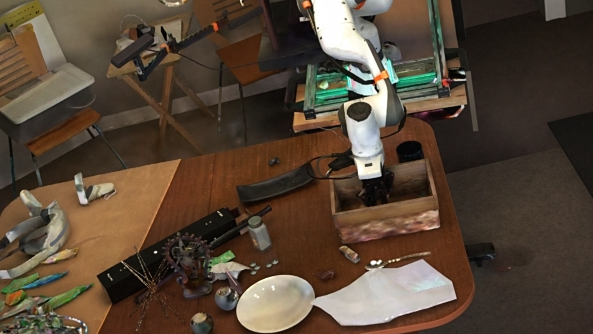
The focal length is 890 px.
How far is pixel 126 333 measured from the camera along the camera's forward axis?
2483 millimetres

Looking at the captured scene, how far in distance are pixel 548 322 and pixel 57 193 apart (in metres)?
1.833

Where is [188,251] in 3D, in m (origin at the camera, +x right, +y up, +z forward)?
(-0.301, -0.234, 2.459)

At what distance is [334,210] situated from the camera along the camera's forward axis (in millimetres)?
2530

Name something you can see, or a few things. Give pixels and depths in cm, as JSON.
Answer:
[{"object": "white plate", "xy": [290, 294], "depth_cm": 245.1}, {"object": "vr headset", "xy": [52, 237], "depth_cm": 284.5}, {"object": "dark ring statue", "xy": [191, 288], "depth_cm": 252.7}, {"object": "wire star ornament", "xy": [145, 311], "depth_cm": 243.2}, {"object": "white sheet", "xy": [413, 281], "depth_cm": 238.9}]

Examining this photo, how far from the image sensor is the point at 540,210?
146.30 inches

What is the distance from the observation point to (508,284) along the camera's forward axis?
3416mm

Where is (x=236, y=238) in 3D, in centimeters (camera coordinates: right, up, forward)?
(-18.4, -22.0, 272.2)

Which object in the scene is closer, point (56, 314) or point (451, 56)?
point (56, 314)

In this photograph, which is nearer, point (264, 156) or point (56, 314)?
point (56, 314)

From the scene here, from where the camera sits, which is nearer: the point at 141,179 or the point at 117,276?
the point at 117,276

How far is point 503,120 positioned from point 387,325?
2244 mm

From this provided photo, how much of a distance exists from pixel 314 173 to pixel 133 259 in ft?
2.092

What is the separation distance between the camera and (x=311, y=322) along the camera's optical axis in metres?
2.352

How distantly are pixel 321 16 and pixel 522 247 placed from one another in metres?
1.538

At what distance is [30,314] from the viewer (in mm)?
2616

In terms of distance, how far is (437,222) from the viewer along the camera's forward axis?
99.93 inches

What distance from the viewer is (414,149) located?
109.41 inches
